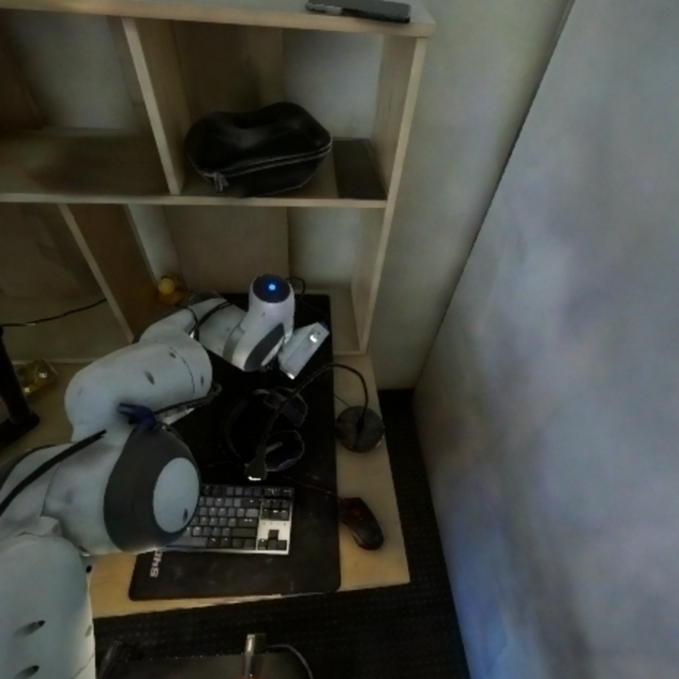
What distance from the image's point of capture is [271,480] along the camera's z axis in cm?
92.9

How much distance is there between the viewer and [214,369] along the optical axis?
3.604ft

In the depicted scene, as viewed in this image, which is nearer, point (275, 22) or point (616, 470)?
point (275, 22)

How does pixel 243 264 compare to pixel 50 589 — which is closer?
pixel 50 589

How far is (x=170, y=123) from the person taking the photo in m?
0.712

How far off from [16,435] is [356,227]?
0.973 metres

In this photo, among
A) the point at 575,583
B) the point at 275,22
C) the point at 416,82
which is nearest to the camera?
the point at 275,22

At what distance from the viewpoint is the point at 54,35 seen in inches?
31.15

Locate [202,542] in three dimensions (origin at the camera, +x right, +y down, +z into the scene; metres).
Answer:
(-0.271, 0.403, 0.813)

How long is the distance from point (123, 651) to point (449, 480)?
1.065m

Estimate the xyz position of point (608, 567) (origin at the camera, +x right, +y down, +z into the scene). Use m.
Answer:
(0.477, 0.405, 0.717)

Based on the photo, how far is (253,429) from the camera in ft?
3.297

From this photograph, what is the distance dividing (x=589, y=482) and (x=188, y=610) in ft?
4.319

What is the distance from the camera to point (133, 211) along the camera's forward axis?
1.080 m

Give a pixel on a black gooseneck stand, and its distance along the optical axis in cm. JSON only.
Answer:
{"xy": [347, 423], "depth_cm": 101.3}

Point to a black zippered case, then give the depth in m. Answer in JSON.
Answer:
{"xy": [239, 147], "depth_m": 0.682}

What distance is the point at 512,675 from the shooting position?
104.3 centimetres

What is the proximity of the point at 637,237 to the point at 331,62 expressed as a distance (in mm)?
668

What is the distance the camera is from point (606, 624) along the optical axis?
0.720 m
